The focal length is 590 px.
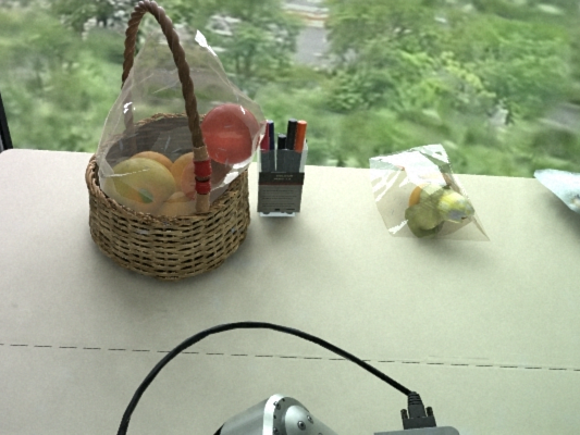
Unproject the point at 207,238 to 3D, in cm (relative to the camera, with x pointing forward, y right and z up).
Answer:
(72.5, -10.3, -2.6)

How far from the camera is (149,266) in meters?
0.716

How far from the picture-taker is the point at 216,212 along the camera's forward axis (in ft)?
2.314

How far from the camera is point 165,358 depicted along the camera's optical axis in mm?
399

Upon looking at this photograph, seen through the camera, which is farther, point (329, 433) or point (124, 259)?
point (124, 259)

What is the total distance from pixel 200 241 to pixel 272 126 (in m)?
0.184

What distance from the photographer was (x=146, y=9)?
65.0 centimetres

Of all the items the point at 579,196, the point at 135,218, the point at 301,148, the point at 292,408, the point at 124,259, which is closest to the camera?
the point at 292,408

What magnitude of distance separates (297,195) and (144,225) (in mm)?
232

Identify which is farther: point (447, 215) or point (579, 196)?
point (579, 196)

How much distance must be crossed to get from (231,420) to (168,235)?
0.368m

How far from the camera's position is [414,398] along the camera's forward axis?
1.392ft

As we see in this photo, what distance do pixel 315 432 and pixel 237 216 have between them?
453mm

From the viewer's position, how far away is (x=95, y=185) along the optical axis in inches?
28.64

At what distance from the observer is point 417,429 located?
39.4cm

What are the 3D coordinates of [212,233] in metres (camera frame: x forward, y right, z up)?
(0.716, -0.095, -0.019)

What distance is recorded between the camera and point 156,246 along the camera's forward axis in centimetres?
70.6
